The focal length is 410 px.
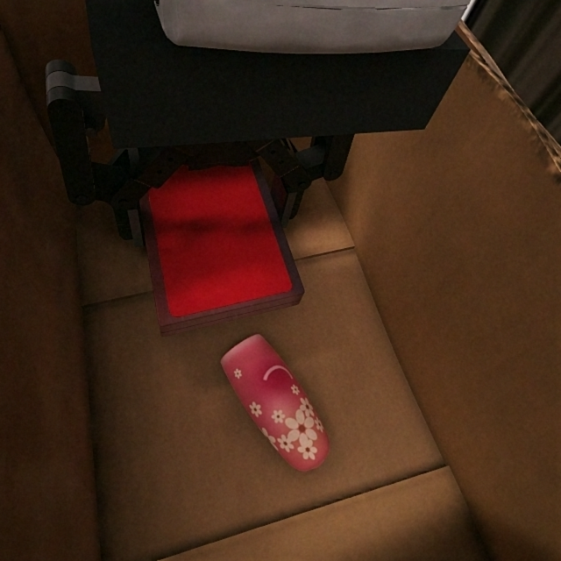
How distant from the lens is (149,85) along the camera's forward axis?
88 millimetres

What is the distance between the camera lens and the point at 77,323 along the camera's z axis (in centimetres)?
23.9

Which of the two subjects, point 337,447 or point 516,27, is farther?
point 516,27

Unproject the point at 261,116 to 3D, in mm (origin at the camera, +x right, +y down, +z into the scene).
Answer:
(-5, -42, 104)

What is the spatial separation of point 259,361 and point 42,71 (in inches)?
7.72

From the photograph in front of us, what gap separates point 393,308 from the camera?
0.890 feet

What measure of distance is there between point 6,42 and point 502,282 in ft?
0.86

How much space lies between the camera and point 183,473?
8.67 inches

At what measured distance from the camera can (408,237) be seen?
237mm

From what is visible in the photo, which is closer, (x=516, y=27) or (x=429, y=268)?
(x=429, y=268)

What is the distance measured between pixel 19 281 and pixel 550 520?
23.7 cm

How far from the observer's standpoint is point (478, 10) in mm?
550

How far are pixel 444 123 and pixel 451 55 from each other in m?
0.09

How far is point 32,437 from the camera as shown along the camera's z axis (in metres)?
0.14

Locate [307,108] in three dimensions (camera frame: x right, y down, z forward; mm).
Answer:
(7, -44, 106)

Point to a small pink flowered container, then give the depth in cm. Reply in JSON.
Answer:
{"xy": [275, 418], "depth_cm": 21.5}

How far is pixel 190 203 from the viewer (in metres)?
0.25

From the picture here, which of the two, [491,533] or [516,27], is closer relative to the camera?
[491,533]
